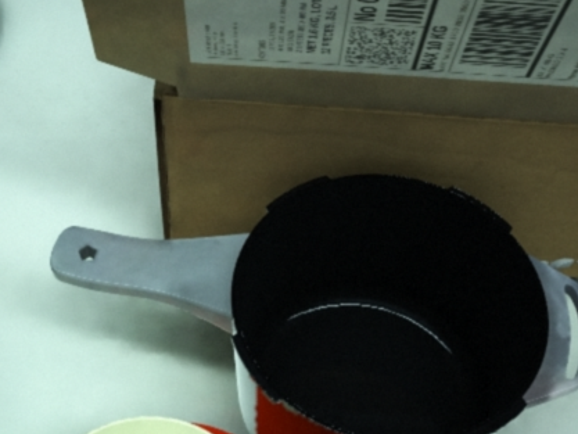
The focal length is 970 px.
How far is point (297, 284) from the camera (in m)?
0.428
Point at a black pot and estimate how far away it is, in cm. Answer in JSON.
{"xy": [349, 271], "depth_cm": 43.3}
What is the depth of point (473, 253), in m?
0.392
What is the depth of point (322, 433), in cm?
32.8
